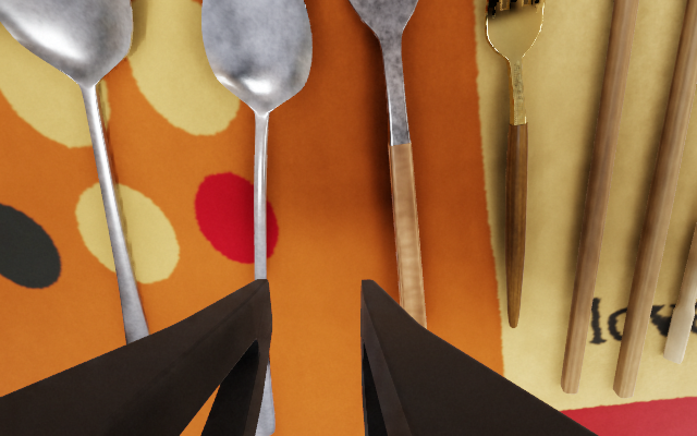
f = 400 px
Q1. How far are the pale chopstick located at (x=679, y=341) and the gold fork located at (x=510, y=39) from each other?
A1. Approximately 15.1 centimetres.

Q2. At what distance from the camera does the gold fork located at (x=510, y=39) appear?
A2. Approximately 12.5 centimetres.

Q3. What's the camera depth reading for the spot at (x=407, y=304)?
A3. Approximately 15.9 centimetres.

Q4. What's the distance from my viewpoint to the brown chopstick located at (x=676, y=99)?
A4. Approximately 13.2 centimetres.

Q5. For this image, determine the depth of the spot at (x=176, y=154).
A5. Approximately 13.8 centimetres.

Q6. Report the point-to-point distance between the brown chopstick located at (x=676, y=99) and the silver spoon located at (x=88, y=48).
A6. Approximately 18.7 centimetres.

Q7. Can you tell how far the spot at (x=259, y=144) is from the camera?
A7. Approximately 13.3 centimetres.

